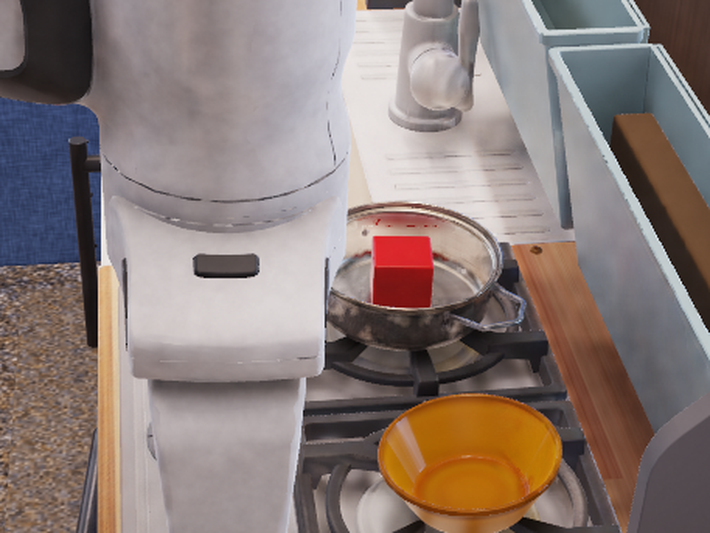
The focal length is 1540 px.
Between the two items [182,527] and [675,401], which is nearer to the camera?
[182,527]

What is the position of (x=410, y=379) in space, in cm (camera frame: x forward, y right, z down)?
(74.3, 2.7, 5.5)

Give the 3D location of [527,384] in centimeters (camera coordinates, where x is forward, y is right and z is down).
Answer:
(76.5, 8.6, 5.9)

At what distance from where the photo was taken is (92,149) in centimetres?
166.7

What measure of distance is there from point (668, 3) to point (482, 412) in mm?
558

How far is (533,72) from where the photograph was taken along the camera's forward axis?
0.803 metres

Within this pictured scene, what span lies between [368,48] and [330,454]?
47.3cm

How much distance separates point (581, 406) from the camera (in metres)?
0.771

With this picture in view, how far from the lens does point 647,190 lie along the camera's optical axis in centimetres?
69.0

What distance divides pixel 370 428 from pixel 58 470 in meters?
0.845

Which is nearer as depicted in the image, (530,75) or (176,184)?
(176,184)

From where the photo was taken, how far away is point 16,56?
50.3cm

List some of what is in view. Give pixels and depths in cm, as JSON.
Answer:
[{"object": "orange bowl", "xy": [487, 446], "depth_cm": 68.7}]

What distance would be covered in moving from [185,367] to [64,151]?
120.7cm

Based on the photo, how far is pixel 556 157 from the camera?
2.596 ft

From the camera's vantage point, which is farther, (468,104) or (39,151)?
(39,151)

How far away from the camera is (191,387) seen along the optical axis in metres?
0.508

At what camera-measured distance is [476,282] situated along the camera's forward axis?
798 millimetres
